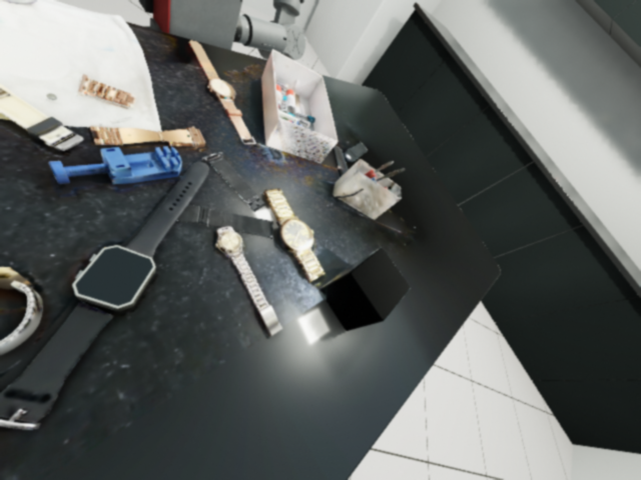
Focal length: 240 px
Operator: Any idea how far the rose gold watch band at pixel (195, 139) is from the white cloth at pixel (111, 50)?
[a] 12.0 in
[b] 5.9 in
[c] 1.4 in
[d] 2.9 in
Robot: [b]
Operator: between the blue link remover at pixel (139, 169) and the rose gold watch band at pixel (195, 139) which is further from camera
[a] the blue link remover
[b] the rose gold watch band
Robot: [b]
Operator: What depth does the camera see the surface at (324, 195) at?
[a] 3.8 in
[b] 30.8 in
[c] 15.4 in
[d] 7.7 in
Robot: [c]
